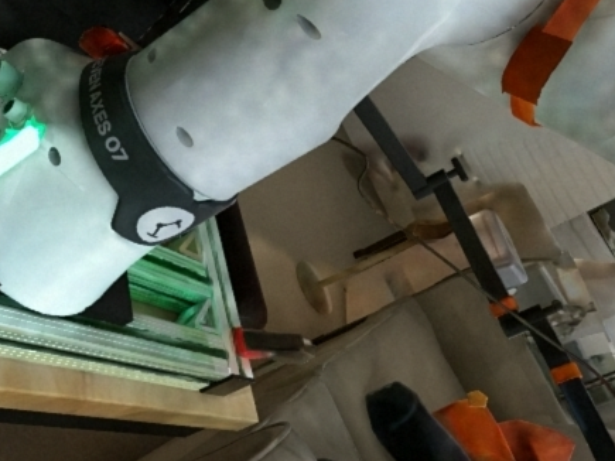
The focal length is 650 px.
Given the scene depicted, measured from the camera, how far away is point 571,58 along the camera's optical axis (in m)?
0.33

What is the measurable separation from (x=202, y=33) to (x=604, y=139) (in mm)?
207

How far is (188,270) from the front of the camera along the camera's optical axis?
2.049 feet

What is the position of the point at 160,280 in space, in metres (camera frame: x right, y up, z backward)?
(-0.131, -0.044, -0.575)

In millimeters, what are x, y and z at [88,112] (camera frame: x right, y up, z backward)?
(-130, 70, -370)

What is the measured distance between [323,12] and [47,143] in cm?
18.4

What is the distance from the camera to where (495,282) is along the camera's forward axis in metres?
0.87

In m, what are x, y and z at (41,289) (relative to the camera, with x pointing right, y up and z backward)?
(-0.170, -0.037, -0.410)

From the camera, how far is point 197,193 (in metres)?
0.38

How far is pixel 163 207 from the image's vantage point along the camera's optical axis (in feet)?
1.25

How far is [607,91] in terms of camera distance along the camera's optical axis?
28.9 cm

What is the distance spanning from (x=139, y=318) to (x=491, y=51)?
1.091ft

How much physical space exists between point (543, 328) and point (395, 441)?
75.0 cm

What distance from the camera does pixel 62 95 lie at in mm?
391

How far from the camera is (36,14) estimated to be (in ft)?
1.67

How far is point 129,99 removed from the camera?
363 millimetres

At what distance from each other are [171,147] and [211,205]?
0.161ft

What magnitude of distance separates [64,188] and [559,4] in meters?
0.29
